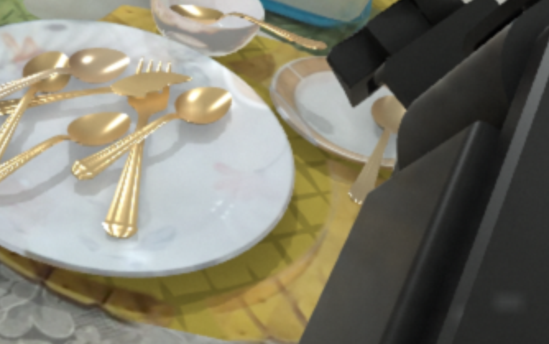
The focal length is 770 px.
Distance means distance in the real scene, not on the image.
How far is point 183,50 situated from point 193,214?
0.570ft

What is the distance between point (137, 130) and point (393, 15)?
0.697ft

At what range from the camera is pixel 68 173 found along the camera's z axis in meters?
0.490

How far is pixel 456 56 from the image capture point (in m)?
0.347

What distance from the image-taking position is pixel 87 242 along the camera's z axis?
0.441m

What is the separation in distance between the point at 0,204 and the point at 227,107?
0.649 feet

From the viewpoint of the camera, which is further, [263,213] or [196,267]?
[263,213]

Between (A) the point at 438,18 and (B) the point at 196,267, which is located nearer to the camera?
(A) the point at 438,18

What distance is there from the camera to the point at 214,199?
20.09 inches

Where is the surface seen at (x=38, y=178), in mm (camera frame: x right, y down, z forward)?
(-150, 5, 477)

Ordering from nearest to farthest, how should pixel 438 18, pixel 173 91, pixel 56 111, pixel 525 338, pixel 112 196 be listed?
pixel 525 338, pixel 438 18, pixel 112 196, pixel 56 111, pixel 173 91

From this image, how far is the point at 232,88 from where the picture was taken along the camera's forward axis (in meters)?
0.597

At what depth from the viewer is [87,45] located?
591 millimetres

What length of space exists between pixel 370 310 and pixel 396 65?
0.173 m

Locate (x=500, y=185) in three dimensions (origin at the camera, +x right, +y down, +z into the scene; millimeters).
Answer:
(50, 2, 184)

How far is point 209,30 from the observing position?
613mm

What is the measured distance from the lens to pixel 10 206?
44.5 centimetres
